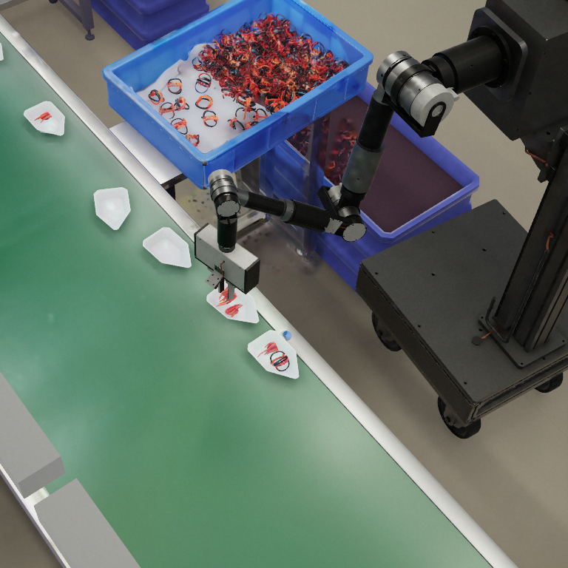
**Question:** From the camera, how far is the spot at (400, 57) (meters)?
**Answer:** It's about 1.94 meters away.

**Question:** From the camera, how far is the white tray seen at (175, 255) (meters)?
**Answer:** It's about 2.32 meters away.

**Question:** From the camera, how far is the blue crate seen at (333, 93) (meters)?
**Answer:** It's about 2.59 meters away.

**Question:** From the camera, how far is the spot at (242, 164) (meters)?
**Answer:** It's about 2.50 meters away.

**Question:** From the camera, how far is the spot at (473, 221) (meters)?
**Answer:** It's about 2.92 meters away.

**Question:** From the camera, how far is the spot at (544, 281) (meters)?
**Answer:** It's about 2.42 meters away.

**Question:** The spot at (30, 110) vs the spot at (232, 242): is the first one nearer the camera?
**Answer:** no

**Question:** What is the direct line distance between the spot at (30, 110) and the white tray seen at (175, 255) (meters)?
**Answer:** I'd say 0.61 meters.

